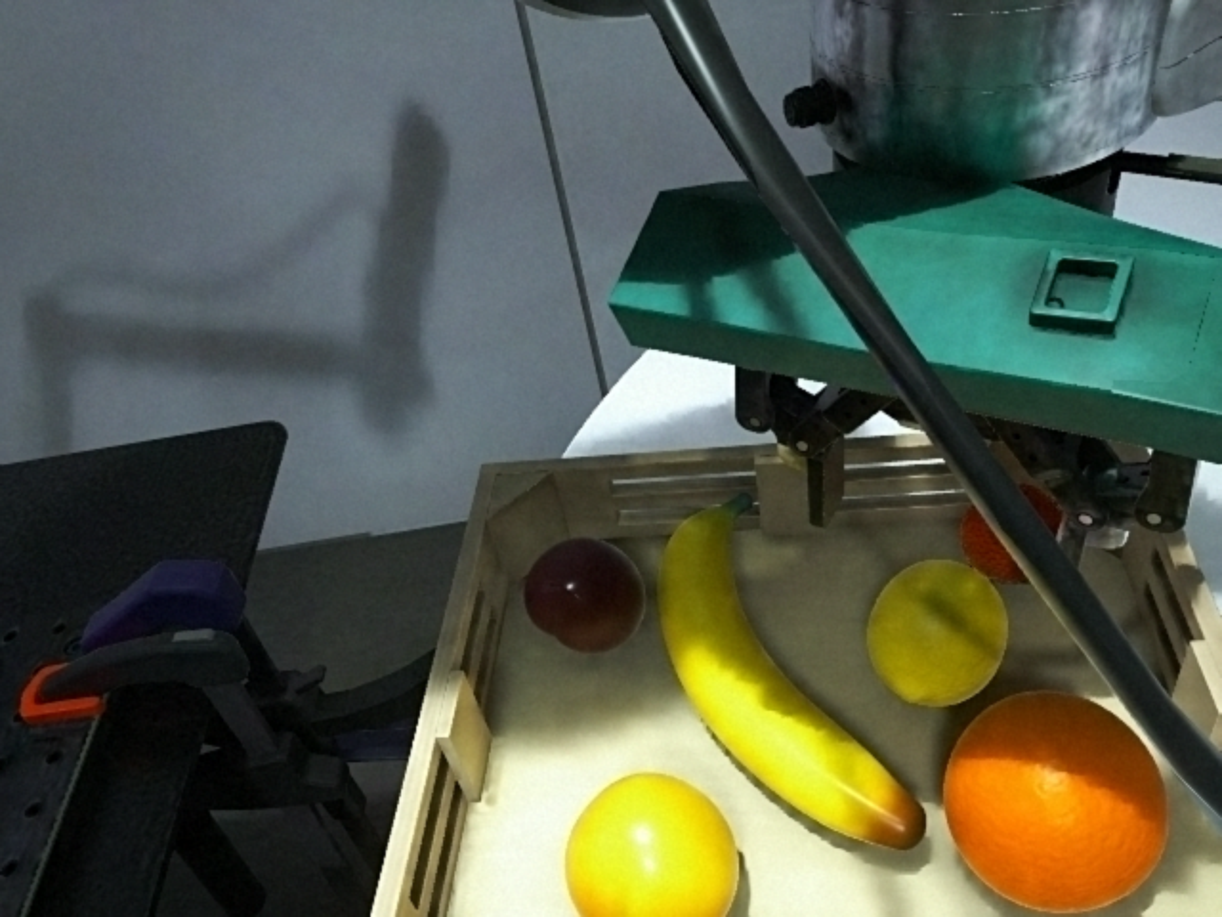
Looking at the picture, what's the actual width of the large orange fruit at (1074, 772) in cm?
That'd be about 7.0cm.
Across, is the dark red fruit at (598, 604) bigger than 10cm? Answer yes or no.
no
Would a 9.5cm slot accommodate the yellow lemon widthwise? Answer yes or no.
yes
